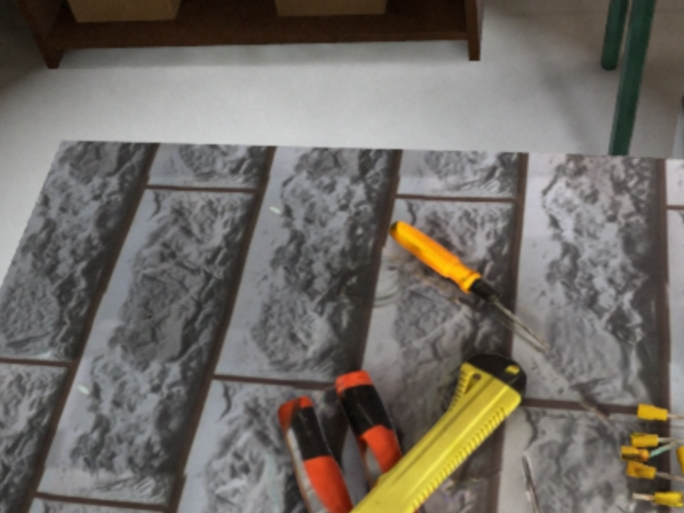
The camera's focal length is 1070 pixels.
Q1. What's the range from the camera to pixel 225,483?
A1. 626 millimeters.

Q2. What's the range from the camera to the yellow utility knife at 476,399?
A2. 615 millimeters.

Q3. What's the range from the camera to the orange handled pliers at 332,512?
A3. 581 millimeters.

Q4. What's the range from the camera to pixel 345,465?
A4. 621 millimeters.

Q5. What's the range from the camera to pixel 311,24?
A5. 1951 millimeters.

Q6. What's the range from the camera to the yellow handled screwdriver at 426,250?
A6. 689 millimeters.

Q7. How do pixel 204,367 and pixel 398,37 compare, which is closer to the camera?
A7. Pixel 204,367.

